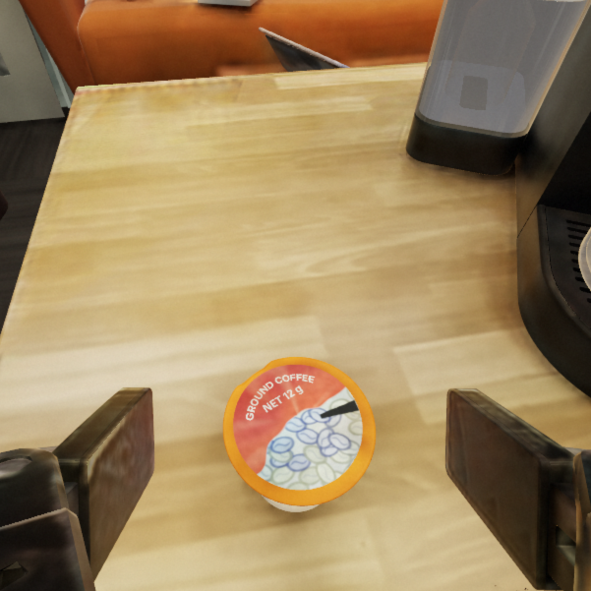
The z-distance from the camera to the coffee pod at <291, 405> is 147 millimeters.
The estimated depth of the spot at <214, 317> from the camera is 224 millimeters.
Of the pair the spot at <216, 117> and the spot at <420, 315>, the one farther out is the spot at <216, 117>.
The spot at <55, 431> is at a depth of 181 millimeters.
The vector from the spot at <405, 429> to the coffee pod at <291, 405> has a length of 69 millimeters.
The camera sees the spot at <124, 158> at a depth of 316 millimeters.
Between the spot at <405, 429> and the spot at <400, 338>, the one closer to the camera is the spot at <405, 429>.
